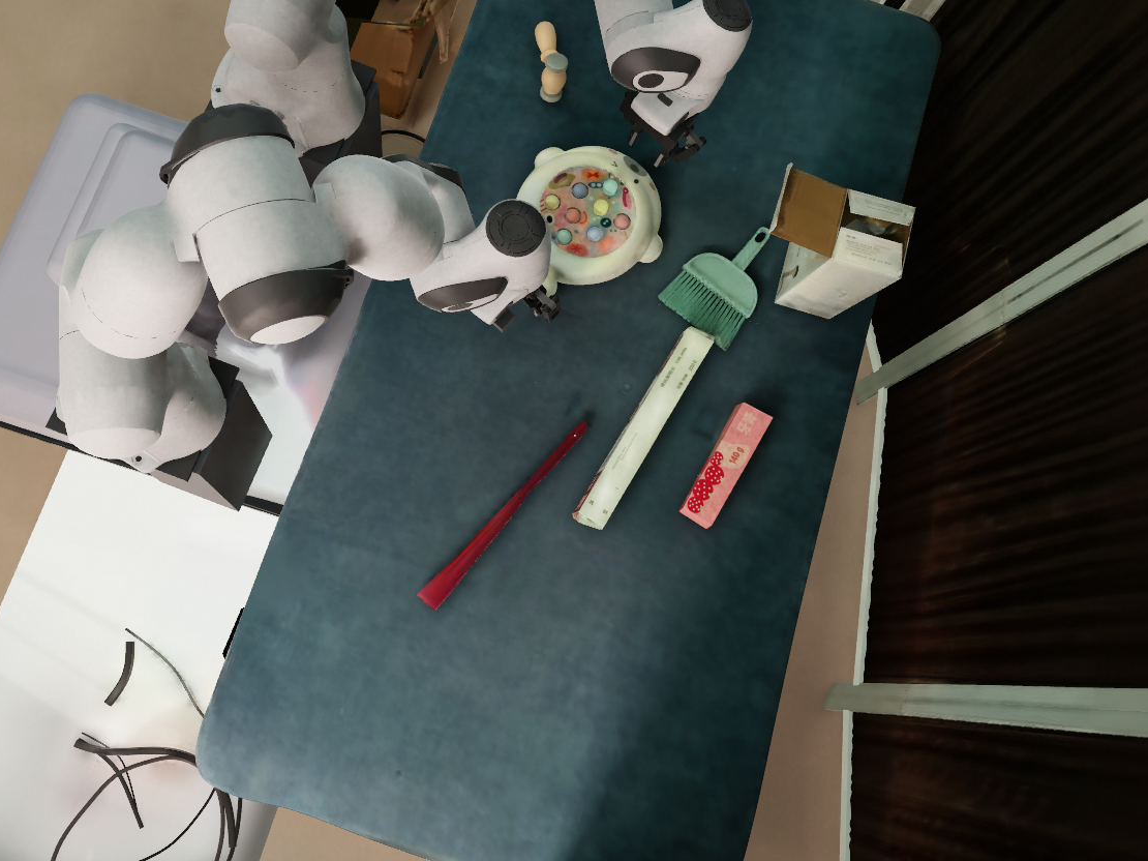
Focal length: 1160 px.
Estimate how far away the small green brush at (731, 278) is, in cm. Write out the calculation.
Real size ≈ 10.5 cm
Endpoints: (700, 254), (756, 297)
Apparent size = √((756 - 700)² + (297 - 254)²) = 71 px
Distance = focal length × real size / apparent size = 1160 × 10.5 / 71 = 171.5 cm
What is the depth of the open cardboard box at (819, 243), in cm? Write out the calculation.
Real size ≈ 19.5 cm
Endpoints: (769, 229), (902, 268)
Apparent size = √((902 - 769)² + (268 - 229)²) = 139 px
Distance = focal length × real size / apparent size = 1160 × 19.5 / 139 = 162.7 cm
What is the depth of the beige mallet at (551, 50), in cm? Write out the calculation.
Real size ≈ 12.7 cm
Endpoints: (549, 21), (555, 101)
Apparent size = √((555 - 549)² + (101 - 21)²) = 80 px
Distance = focal length × real size / apparent size = 1160 × 12.7 / 80 = 184.2 cm
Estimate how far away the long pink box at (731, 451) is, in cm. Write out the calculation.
Real size ≈ 18.4 cm
Endpoints: (693, 520), (756, 408)
Apparent size = √((756 - 693)² + (520 - 408)²) = 129 px
Distance = focal length × real size / apparent size = 1160 × 18.4 / 129 = 165.5 cm
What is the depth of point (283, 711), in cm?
151.4
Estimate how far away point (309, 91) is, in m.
1.585
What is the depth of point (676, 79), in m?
1.459
